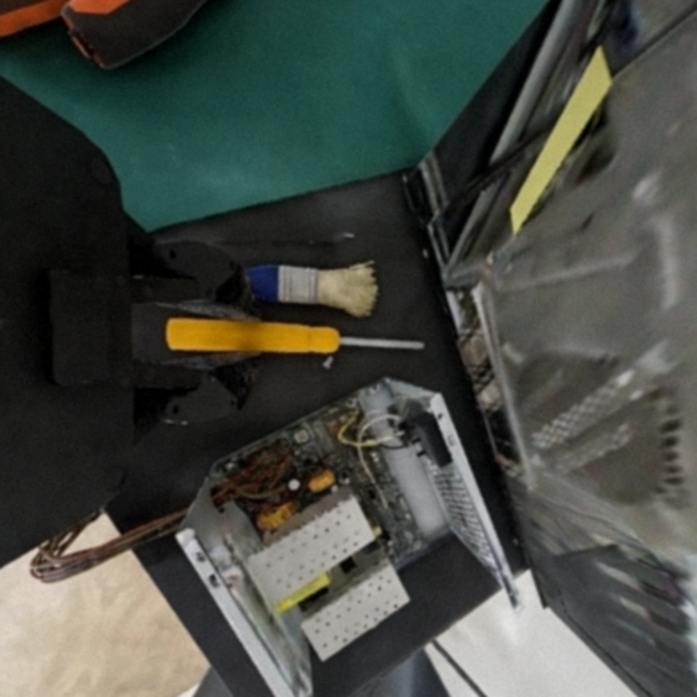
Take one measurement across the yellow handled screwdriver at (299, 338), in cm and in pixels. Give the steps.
Physical size ≈ 16.8 cm
Opposite edges: (166, 333), (423, 343)
Size in the image = √((423 - 166)² + (343 - 333)²) = 257 px
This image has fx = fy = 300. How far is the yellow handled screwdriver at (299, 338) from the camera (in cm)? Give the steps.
Depth = focal length · physical size / size in the image = 300 · 16.8 / 257 = 19.6 cm
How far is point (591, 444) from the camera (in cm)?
16.8
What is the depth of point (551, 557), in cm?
25.2
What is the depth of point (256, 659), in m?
0.14
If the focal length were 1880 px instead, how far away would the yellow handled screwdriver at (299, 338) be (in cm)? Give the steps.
Depth = focal length · physical size / size in the image = 1880 · 16.8 / 257 = 122.9 cm
